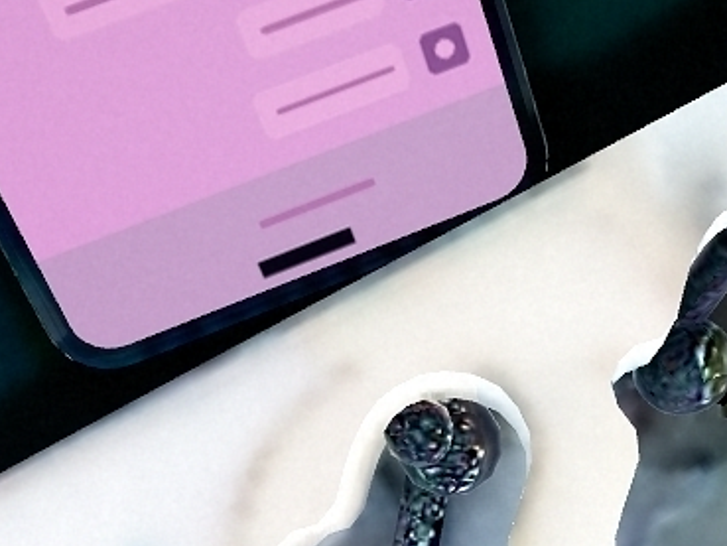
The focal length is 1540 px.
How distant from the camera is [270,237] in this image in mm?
220

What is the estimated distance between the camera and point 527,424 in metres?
0.193

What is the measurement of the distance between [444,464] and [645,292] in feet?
0.140

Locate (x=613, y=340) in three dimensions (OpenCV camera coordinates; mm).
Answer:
(32, 8, 193)

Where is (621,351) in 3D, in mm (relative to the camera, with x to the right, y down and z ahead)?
(33, 10, 193)

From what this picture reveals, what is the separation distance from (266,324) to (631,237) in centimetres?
6.5

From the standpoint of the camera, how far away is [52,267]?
21.5 cm

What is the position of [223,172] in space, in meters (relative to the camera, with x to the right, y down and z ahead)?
(-0.019, -0.014, 0.214)

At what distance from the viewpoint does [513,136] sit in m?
0.221

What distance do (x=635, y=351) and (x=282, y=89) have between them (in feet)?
0.194

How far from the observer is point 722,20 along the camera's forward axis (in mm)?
229

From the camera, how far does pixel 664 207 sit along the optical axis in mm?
194

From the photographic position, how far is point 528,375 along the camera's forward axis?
0.636ft

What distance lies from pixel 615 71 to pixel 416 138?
1.35 inches

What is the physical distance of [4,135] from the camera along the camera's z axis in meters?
0.205

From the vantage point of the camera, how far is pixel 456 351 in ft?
0.640

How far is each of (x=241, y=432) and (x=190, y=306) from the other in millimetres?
31

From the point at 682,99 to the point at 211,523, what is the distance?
0.318ft
